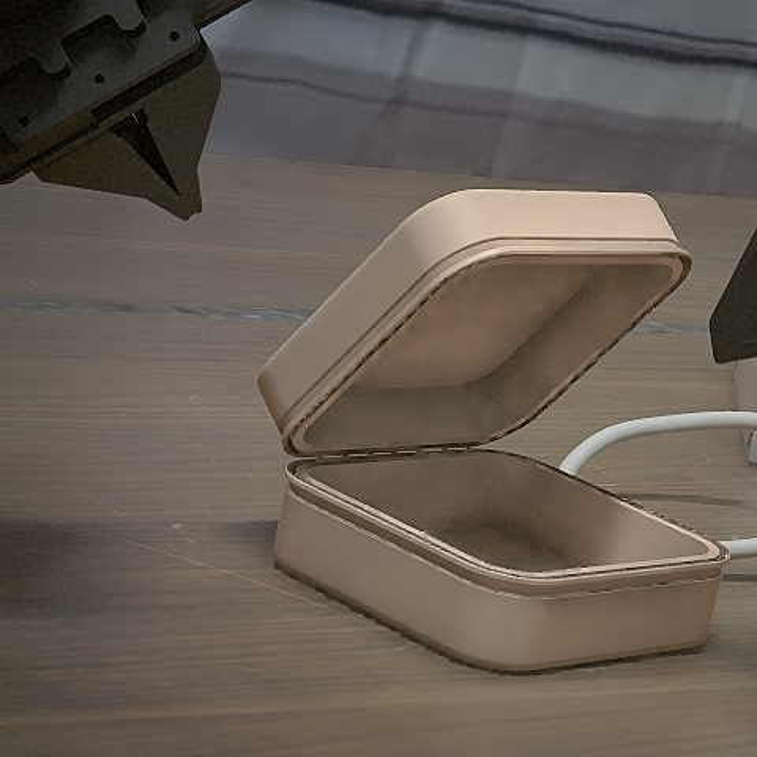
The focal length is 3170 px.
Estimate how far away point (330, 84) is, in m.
1.48
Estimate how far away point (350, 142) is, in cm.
149.7
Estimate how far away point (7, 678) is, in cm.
74.1
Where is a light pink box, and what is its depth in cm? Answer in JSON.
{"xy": [581, 584], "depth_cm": 82.9}
